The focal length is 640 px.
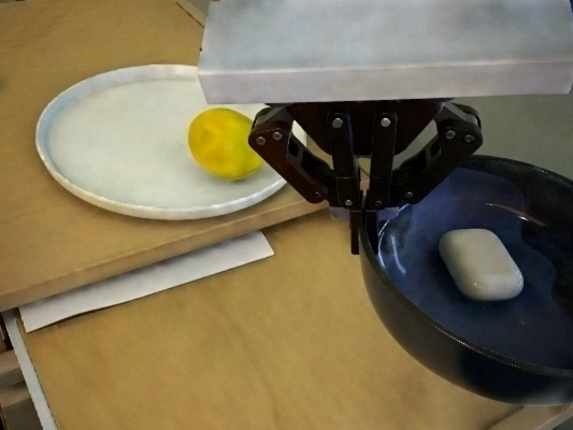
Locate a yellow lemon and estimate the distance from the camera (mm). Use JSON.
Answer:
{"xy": [208, 138], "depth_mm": 564}

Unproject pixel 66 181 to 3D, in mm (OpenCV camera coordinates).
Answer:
(-191, -29, 554)

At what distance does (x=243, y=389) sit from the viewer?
1.562 ft

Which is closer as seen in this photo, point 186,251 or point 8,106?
point 186,251

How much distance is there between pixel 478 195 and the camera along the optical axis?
0.47 metres

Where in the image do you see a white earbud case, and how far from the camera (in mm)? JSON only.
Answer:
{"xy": [487, 275], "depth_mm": 413}

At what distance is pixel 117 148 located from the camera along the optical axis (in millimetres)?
620

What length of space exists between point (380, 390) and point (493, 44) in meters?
0.33

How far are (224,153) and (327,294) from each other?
0.15 m

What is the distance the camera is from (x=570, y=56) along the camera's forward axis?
0.707 ft

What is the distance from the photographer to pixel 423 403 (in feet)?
1.59

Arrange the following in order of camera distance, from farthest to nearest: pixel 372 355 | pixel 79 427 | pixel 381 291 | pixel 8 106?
pixel 8 106
pixel 372 355
pixel 79 427
pixel 381 291

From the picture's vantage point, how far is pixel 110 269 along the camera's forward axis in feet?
1.71

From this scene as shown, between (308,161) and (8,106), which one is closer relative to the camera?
(308,161)

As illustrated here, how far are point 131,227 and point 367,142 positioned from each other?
0.883 feet

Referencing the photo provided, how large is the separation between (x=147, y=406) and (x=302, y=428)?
11.1cm

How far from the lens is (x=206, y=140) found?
56.4cm

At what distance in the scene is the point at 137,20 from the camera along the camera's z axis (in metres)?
0.87

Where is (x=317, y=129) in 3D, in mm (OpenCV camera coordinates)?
(17, -46, 349)
